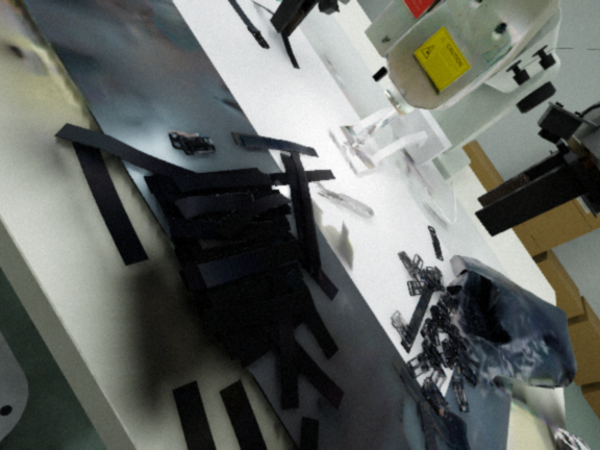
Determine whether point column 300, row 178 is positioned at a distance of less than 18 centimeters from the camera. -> no
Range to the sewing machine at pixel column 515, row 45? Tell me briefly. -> 36.5 centimeters or so.
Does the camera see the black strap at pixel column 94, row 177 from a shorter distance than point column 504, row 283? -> yes
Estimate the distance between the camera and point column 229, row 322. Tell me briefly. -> Maybe 26.2 centimeters.
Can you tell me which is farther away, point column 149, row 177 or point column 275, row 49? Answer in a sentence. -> Point column 275, row 49 is the more distant one.
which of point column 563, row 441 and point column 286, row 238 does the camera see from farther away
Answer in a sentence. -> That's point column 563, row 441.
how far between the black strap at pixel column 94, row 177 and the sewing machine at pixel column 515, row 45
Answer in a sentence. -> My estimate is 43.1 centimeters.
